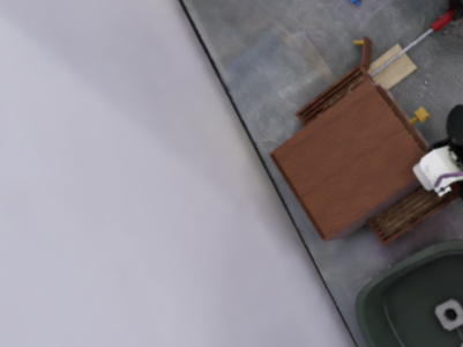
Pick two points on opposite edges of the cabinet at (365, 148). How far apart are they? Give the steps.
Real size ≈ 29.7 cm
Endpoints: (328, 88), (415, 227)
Size in the image = sqrt((415 - 328)^2 + (227 - 88)^2) = 164 px
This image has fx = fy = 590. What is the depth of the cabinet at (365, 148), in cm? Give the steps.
Distance from the camera = focal length * real size / size in the image = 590 * 29.7 / 164 = 106.8 cm
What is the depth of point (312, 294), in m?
1.135
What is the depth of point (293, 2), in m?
1.210
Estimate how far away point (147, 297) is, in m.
0.727
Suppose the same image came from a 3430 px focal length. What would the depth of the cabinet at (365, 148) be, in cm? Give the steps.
Distance from the camera = focal length * real size / size in the image = 3430 * 29.7 / 164 = 621.2 cm
